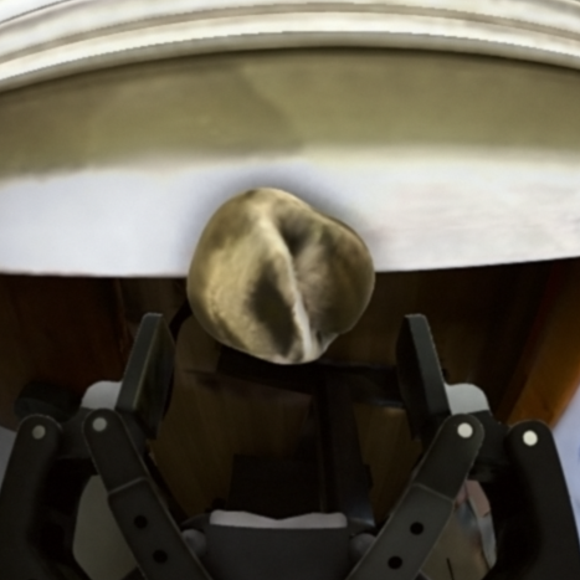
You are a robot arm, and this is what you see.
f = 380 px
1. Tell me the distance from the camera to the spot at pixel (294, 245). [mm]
114 millimeters
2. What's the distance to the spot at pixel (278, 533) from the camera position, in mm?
74 millimeters
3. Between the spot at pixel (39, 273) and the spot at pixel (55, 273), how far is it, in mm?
10 millimeters
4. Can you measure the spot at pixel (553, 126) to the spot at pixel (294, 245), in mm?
110 millimeters
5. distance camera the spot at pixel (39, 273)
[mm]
149 millimeters
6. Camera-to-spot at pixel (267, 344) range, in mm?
124 millimeters
